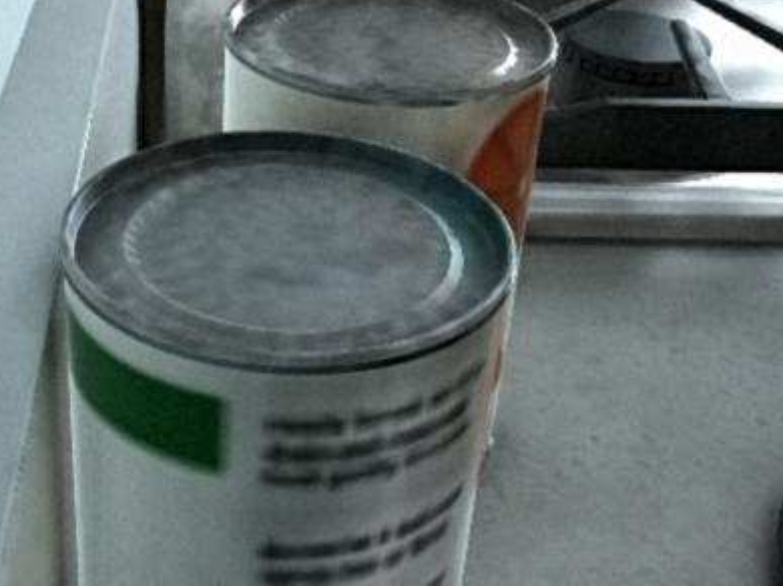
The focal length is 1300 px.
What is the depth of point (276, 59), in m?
0.281
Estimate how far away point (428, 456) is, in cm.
19.9
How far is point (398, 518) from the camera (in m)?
0.202
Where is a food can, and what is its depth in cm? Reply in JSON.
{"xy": [320, 408], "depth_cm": 18.5}
